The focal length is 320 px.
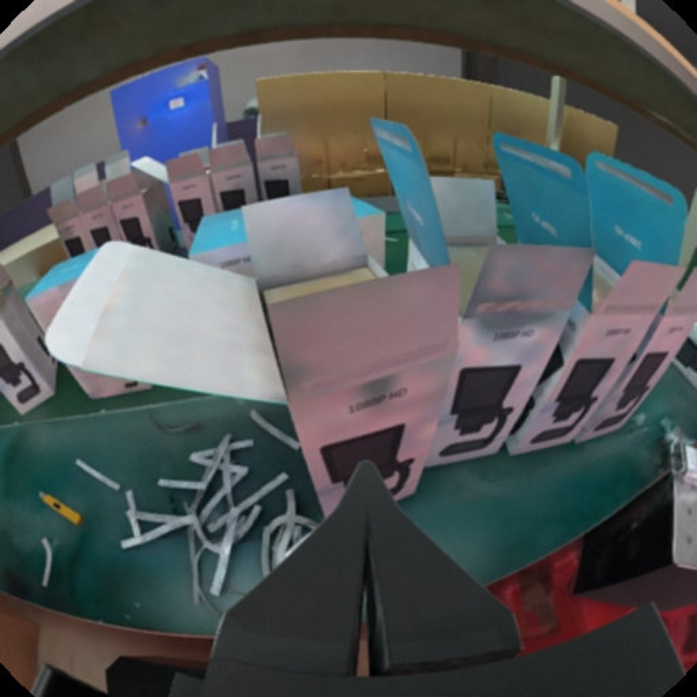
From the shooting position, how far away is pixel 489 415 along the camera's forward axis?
31.6 cm

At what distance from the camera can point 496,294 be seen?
202 mm

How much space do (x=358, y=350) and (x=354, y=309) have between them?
0.026m

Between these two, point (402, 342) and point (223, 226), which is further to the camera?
point (223, 226)

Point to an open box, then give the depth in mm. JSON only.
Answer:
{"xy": [259, 335], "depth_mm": 208}

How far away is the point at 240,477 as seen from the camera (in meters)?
0.372

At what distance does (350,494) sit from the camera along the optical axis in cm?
7.7

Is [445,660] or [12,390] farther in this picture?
[12,390]

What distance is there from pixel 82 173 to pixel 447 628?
111.0 cm

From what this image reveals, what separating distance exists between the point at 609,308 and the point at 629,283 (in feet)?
0.102

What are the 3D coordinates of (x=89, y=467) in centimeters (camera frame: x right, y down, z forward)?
(-40.5, 18.6, 36.7)

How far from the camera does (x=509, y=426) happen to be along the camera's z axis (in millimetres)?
340

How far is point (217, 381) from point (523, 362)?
0.820 feet

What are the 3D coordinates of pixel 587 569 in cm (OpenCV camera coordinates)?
(45.6, 42.2, 39.3)

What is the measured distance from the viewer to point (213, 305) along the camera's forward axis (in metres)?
0.206

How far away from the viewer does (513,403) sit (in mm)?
307

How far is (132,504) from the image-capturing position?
0.335 meters

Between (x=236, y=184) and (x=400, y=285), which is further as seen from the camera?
(x=236, y=184)
